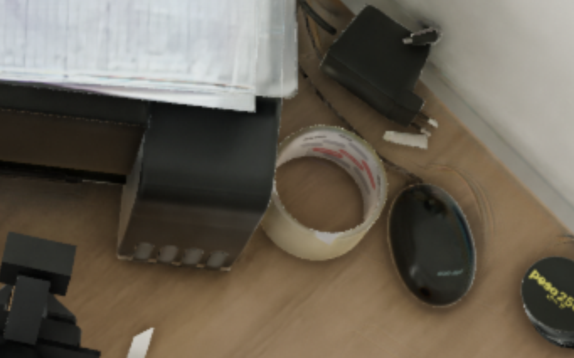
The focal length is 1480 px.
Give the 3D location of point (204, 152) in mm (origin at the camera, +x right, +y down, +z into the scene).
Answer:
(-53, -17, 944)

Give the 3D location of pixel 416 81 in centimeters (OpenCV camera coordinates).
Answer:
(10.0, -7.5, 114.8)

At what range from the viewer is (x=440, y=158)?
1.165m

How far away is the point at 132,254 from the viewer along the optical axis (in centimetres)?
107.1

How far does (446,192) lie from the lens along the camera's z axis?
113.7cm

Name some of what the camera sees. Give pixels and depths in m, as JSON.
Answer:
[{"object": "white strip", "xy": [142, 338], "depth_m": 1.058}, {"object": "black computer mouse", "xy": [431, 226], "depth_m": 1.108}, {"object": "round black label", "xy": [547, 283], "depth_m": 1.127}, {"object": "black power adapter", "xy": [362, 56], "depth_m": 1.146}, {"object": "wide tape roll", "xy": [362, 168], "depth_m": 1.121}]

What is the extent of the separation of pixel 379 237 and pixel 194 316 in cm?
15.8

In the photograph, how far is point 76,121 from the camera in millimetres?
934

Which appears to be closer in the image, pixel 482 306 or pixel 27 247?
pixel 27 247

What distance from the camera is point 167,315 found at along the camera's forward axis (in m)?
1.074

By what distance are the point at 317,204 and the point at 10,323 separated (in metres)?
0.316

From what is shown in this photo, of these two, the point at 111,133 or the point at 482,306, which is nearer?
the point at 111,133

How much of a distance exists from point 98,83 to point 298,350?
0.935ft

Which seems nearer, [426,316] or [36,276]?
[36,276]

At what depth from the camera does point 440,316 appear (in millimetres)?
1117

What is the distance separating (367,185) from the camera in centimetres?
112.3

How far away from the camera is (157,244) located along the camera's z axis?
1035 millimetres

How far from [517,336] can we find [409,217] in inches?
4.82
